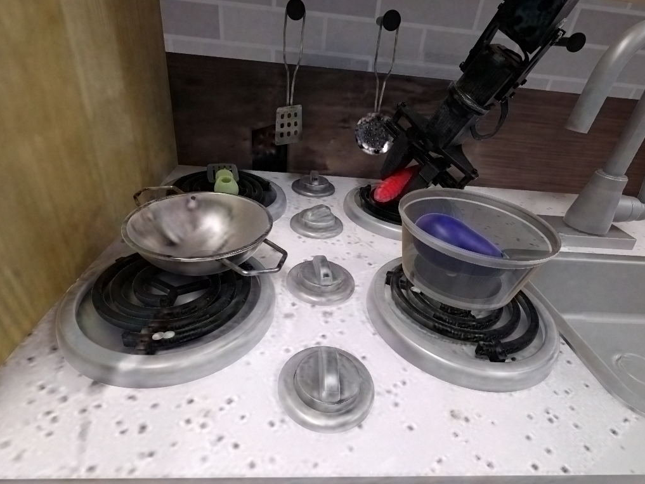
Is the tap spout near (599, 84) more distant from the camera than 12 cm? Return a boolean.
True
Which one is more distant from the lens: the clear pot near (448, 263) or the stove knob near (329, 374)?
The clear pot.
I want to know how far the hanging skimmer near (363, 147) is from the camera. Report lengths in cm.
Approx. 40.5 cm.
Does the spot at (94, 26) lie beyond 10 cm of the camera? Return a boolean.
True
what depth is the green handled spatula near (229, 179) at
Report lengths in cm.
Approx. 34.4 cm.
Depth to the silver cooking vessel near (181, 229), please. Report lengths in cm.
Approx. 27.4 cm.
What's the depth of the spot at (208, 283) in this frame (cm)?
Approx. 25.2 cm.
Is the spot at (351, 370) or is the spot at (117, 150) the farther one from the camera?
The spot at (117, 150).
